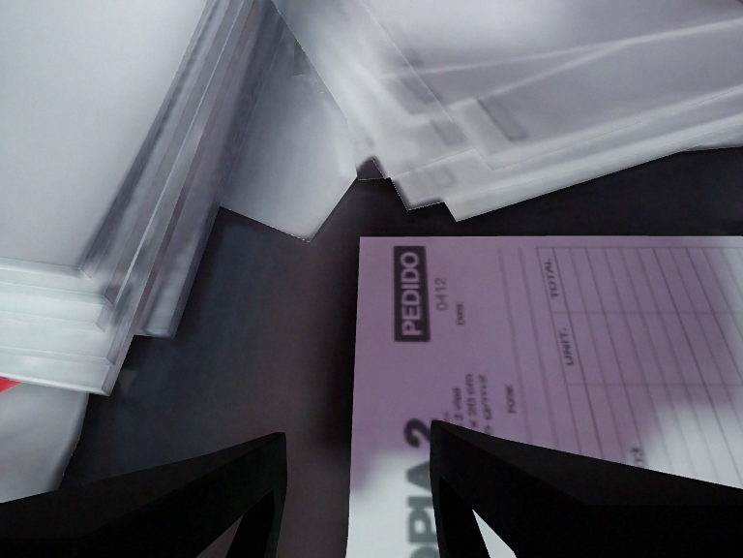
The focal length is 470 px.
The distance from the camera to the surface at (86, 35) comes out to 170 mm.
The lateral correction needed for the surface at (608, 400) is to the right.
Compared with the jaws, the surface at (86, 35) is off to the left.
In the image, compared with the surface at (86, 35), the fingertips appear lower.
